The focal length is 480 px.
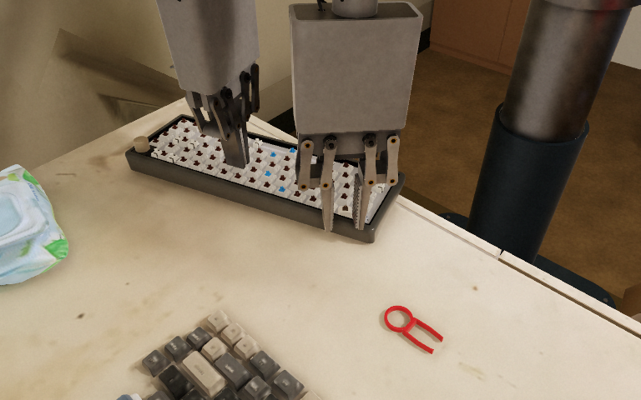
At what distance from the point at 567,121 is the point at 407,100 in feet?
1.605

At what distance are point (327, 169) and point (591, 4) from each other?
0.459m

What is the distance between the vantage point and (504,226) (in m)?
0.925

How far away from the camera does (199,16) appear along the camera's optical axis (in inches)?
15.83

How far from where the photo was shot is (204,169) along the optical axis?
56.5 cm

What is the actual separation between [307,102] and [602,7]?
0.481 meters

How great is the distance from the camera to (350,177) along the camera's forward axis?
56.0 cm

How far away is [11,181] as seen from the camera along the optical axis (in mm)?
546

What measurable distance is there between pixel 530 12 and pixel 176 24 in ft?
1.785

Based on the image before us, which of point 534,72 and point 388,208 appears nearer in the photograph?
point 388,208

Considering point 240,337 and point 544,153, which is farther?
point 544,153

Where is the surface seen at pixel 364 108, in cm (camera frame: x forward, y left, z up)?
(39.3, -3.6, 7.4)

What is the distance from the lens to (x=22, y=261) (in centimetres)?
47.3

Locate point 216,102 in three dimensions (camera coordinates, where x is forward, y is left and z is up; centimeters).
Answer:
(46.8, 10.1, 9.5)

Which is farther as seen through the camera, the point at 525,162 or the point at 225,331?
the point at 525,162

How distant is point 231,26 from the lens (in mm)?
447

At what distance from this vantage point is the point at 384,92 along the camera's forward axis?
38.5 cm

